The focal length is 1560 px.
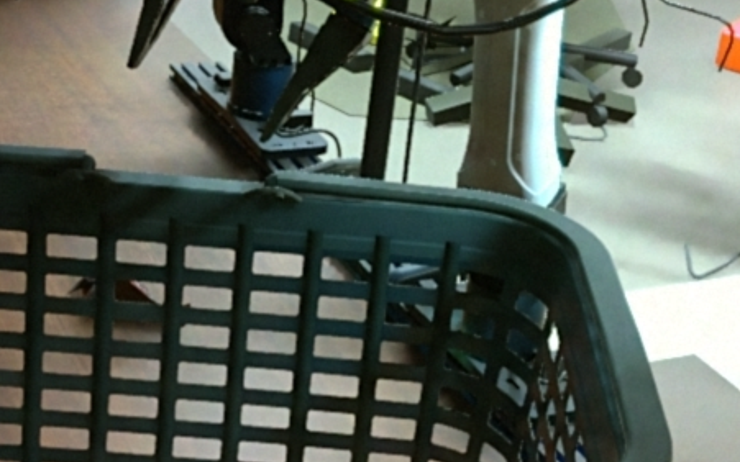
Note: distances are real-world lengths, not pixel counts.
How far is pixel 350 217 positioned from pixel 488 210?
2.86 inches

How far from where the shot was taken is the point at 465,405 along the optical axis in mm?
1172

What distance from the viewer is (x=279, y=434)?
0.864 meters

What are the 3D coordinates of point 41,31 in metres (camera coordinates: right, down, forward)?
(-0.386, -0.235, 1.850)

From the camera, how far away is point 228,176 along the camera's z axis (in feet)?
4.983

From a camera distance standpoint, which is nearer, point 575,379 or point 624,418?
point 624,418

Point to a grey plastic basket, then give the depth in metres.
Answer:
(30, 200), 0.814 metres

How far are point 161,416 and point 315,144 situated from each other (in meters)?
0.687

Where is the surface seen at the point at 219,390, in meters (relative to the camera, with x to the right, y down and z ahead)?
(-0.082, 0.087, 0.854)

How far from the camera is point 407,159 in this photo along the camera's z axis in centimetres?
135.4

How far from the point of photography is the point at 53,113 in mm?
1619

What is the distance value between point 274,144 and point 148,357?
2.224ft

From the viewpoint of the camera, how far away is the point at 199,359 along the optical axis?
847 millimetres

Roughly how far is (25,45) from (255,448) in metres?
0.857

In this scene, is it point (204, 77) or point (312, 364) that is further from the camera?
point (204, 77)

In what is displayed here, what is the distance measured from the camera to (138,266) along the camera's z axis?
2.713 feet

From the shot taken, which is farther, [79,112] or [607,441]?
[79,112]

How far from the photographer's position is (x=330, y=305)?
4.252ft
